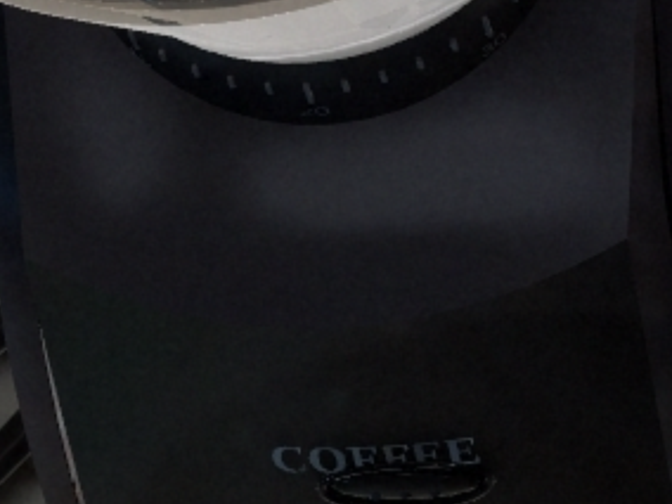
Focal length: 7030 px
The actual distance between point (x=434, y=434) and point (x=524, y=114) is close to 5.1 centimeters.
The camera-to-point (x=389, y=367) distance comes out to 96.6 centimeters.
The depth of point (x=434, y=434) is 98.0 centimeters.
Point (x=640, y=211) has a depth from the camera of 95.9 centimeters.
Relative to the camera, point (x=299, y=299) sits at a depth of 95.9 centimeters.
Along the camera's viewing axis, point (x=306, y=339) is 96.1 centimeters out.
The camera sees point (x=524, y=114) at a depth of 95.6 centimeters.
